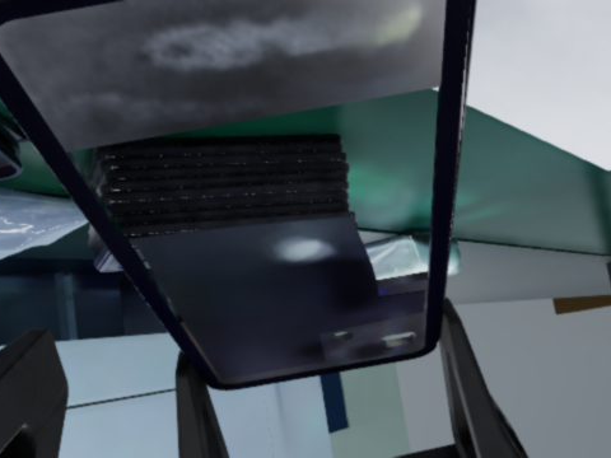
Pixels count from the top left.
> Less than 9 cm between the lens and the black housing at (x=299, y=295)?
No.
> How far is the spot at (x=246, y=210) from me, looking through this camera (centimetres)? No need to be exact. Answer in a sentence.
The spot at (x=246, y=210) sits 46 cm from the camera.
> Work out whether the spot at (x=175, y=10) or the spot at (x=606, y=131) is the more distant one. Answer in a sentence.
Between the spot at (x=606, y=131) and the spot at (x=175, y=10), the one that lies farther from the camera is the spot at (x=606, y=131).
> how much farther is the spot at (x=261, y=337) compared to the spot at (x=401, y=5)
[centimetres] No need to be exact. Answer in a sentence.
The extra depth of the spot at (x=261, y=337) over the spot at (x=401, y=5) is 9 cm.
